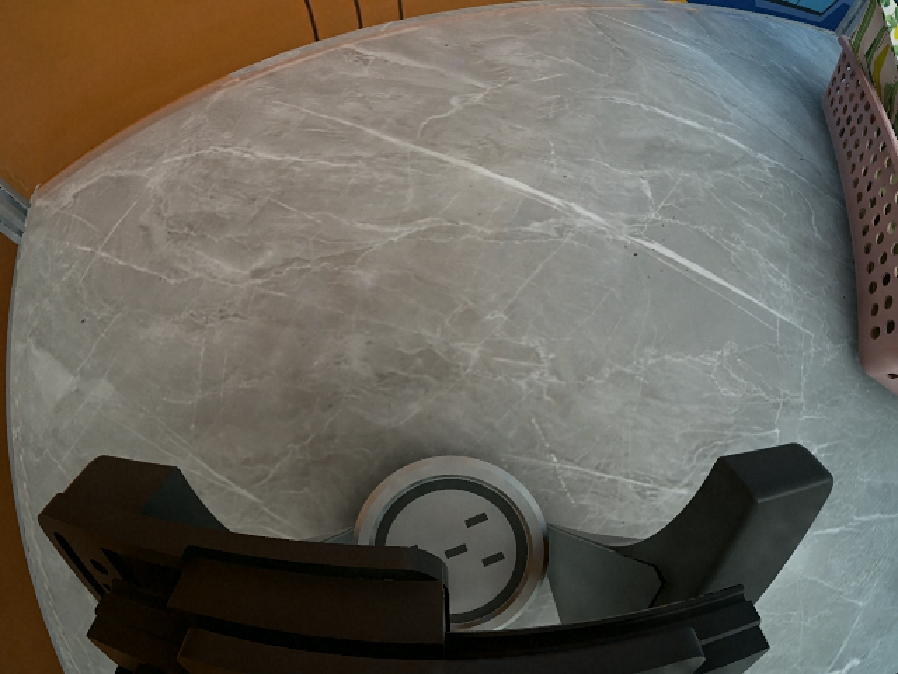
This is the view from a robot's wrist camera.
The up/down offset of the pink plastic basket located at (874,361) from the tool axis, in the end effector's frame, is 5 cm up.
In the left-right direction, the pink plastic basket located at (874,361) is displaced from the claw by 26 cm right.
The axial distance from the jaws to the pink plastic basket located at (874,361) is 3 cm.
